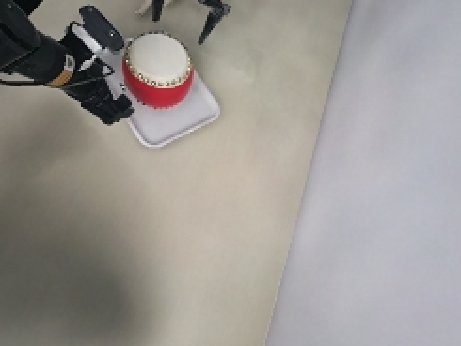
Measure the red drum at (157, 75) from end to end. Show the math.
True span ≈ 14.6 cm
Edge pixels: (157, 31), (157, 109)
Span in the image = 109 − 31 = 78 px
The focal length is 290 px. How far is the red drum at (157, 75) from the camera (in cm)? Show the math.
Distance from the camera = focal length × true span ÷ span in the image = 290 × 14.6 ÷ 78 = 54.3 cm
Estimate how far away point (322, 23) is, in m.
0.885
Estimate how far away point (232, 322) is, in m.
0.536
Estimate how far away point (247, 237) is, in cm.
59.7
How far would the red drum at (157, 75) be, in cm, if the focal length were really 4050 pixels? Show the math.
Distance from the camera = focal length × true span ÷ span in the image = 4050 × 14.6 ÷ 78 = 758.1 cm
